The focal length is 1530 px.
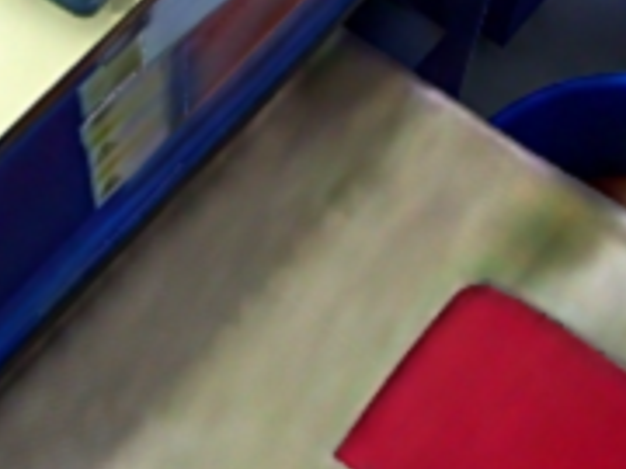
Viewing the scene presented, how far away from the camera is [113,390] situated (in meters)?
1.212

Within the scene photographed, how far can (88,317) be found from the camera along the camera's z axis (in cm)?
123.6

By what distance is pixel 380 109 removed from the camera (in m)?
1.331

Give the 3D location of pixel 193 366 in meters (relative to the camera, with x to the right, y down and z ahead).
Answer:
(-0.096, 0.105, 1.224)

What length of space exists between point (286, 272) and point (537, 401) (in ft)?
0.743

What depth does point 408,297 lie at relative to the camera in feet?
4.137

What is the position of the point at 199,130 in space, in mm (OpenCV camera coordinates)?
(-87, -80, 1170)

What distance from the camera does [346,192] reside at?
4.252 ft

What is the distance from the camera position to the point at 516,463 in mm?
1217

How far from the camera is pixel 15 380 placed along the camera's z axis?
1.210 metres

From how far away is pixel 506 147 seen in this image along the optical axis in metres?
1.323

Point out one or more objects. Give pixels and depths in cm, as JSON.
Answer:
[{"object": "paper note", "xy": [179, 12], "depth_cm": 100.4}]
